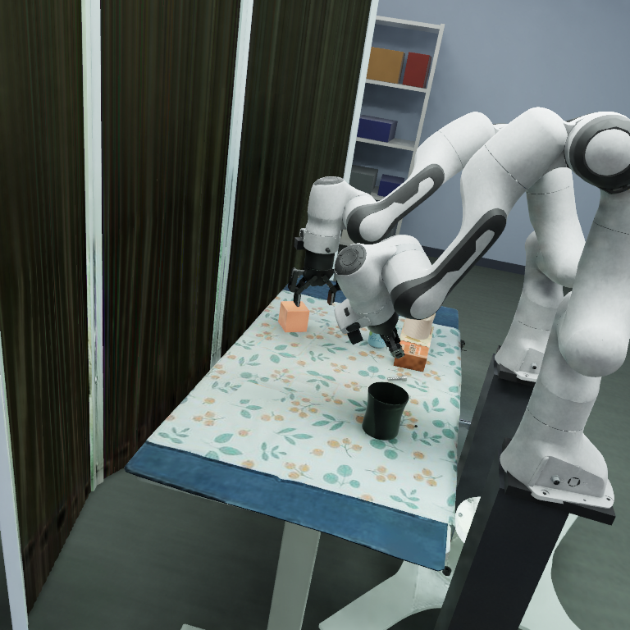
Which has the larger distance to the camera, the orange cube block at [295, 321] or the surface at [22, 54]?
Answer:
The orange cube block at [295, 321]
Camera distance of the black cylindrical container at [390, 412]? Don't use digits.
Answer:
One hundred eighteen centimetres
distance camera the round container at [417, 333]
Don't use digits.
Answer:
One hundred fifty-nine centimetres
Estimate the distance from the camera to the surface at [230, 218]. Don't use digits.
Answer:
One hundred ninety-nine centimetres
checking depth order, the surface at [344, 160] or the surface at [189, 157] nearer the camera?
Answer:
The surface at [189, 157]
